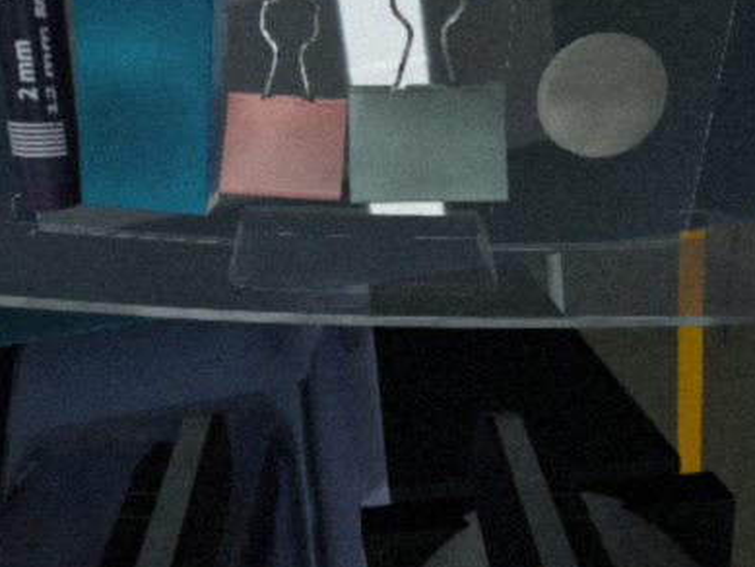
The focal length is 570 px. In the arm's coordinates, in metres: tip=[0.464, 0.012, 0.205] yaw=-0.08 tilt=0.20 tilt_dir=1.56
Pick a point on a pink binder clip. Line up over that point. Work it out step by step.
Pink binder clip: at (274, 160)
Going straight down, the gripper lands at: (348, 236)
Offset right in the image ≈ -0.021 m
Offset up in the image ≈ 0.047 m
Image right, in the arm's axes = (cos(yaw), sin(yaw)) = (cos(-0.08), sin(-0.08)) = (0.997, -0.080)
Image up, in the arm's axes = (-sin(yaw), cos(yaw)) = (0.080, 0.997)
Move = offset right × image right + offset up × image up = -0.021 × (0.997, -0.080) + 0.047 × (0.080, 0.997) = (-0.017, 0.049) m
Target = tip + move = (0.464, 0.012) + (-0.017, 0.049) = (0.447, 0.061) m
Distance to move = √((-0.017)² + 0.049²) = 0.052 m
Lined up already (within 0.02 m)? 0.052 ≥ 0.02, so no
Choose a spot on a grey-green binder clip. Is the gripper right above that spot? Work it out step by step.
Grey-green binder clip: at (441, 142)
Going straight down, the gripper lands at: (348, 236)
Offset right in the image ≈ 0.024 m
Offset up in the image ≈ 0.052 m
Image right, in the arm's axes = (cos(yaw), sin(yaw)) = (cos(-0.08), sin(-0.08)) = (0.997, -0.080)
Image up, in the arm's axes = (-sin(yaw), cos(yaw)) = (0.080, 0.997)
Move = offset right × image right + offset up × image up = 0.024 × (0.997, -0.080) + 0.052 × (0.080, 0.997) = (0.028, 0.050) m
Target = tip + move = (0.464, 0.012) + (0.028, 0.050) = (0.492, 0.062) m
Distance to move = √(0.028² + 0.050²) = 0.057 m
Lined up (within 0.02 m)? 0.057 ≥ 0.02, so no
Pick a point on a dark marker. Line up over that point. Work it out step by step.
Dark marker: at (30, 10)
Going straight down, the gripper lands at: (348, 236)
Offset right in the image ≈ -0.077 m
Offset up in the image ≈ 0.084 m
Image right, in the arm's axes = (cos(yaw), sin(yaw)) = (cos(-0.08), sin(-0.08)) = (0.997, -0.080)
Image up, in the arm's axes = (-sin(yaw), cos(yaw)) = (0.080, 0.997)
Move = offset right × image right + offset up × image up = -0.077 × (0.997, -0.080) + 0.084 × (0.080, 0.997) = (-0.070, 0.090) m
Target = tip + move = (0.464, 0.012) + (-0.070, 0.090) = (0.394, 0.102) m
Distance to move = √((-0.070)² + 0.090²) = 0.114 m
Lined up already (within 0.02 m)? 0.114 ≥ 0.02, so no
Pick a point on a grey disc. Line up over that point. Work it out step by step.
Grey disc: at (594, 103)
Going straight down, the gripper lands at: (348, 236)
Offset right in the image ≈ 0.059 m
Offset up in the image ≈ 0.063 m
Image right, in the arm's axes = (cos(yaw), sin(yaw)) = (cos(-0.08), sin(-0.08)) = (0.997, -0.080)
Image up, in the arm's axes = (-sin(yaw), cos(yaw)) = (0.080, 0.997)
Move = offset right × image right + offset up × image up = 0.059 × (0.997, -0.080) + 0.063 × (0.080, 0.997) = (0.064, 0.058) m
Target = tip + move = (0.464, 0.012) + (0.064, 0.058) = (0.528, 0.070) m
Distance to move = √(0.064² + 0.058²) = 0.086 m
Lined up already (within 0.02 m)? 0.086 ≥ 0.02, so no
